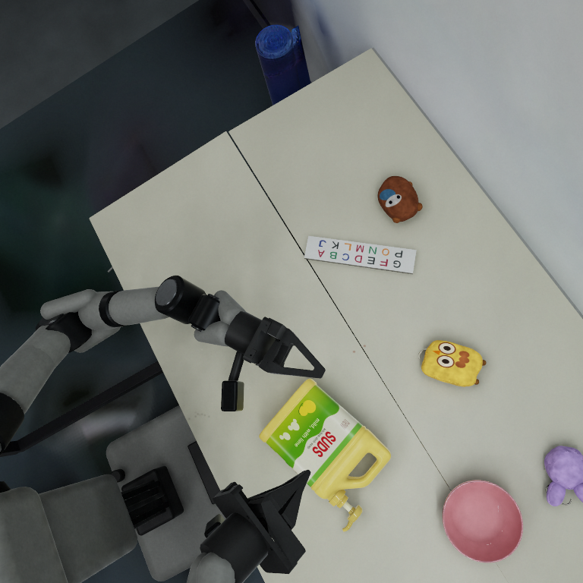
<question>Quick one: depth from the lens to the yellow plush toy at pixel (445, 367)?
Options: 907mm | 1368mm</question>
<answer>907mm</answer>
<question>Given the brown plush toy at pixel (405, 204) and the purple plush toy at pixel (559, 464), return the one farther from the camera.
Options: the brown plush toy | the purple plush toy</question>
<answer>the brown plush toy</answer>
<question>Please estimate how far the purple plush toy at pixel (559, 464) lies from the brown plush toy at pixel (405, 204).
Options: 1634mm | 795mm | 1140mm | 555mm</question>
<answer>555mm</answer>
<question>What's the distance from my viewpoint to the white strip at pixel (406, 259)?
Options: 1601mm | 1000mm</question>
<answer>1000mm</answer>
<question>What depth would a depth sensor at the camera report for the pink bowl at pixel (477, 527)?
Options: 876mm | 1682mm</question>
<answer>876mm</answer>
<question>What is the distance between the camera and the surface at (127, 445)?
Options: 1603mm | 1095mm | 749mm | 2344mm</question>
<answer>1603mm</answer>
